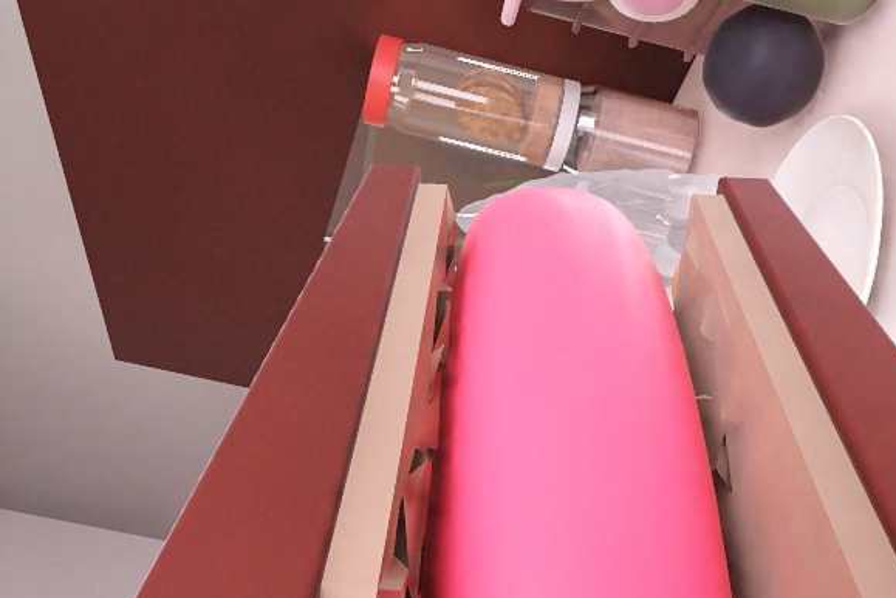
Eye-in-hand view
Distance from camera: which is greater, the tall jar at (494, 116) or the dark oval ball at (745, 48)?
tall jar
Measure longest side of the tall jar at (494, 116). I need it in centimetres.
16.1
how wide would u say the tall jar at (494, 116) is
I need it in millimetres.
89
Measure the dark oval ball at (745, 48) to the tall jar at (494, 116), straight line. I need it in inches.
12.8
